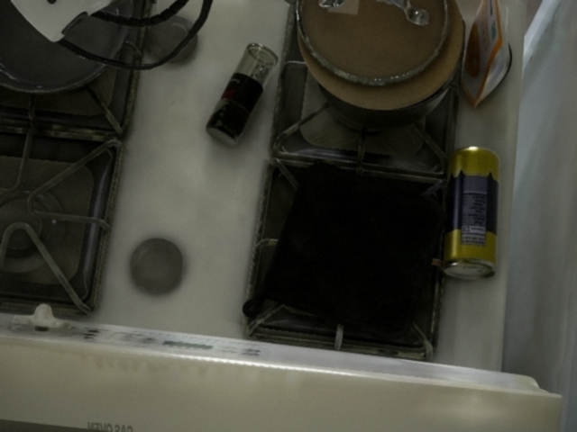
Estimate how far from the lens the yellow can located at (463, 213) is. Measure in inches. Tell me briefly. Answer: 44 inches or so.
Order the food pouch located at (480, 55) and the knob located at (41, 319) by distance to the camera: which is closest? Tell me briefly. Answer: Going with the knob.
So how far away from us is the spice jar located at (243, 101) in this picture in inches? Tell me briefly. Answer: Estimated at 46 inches.
How distant is the spice jar located at (243, 101) from the spot at pixel (301, 317) in inches? Answer in a sentence. Answer: The distance is about 10 inches.
What's the range from the camera to the spot at pixel (381, 325) in inches? Answer in a sentence. Answer: I'd say 43 inches.
Length of the straight line joining the grate located at (22, 175) and the black potholder located at (357, 265) in inches? Tell me briefly. Answer: Roughly 16 inches.
Depth of the spot at pixel (340, 98) from the viewer in inches? Tell me briefly. Answer: 43 inches, roughly.
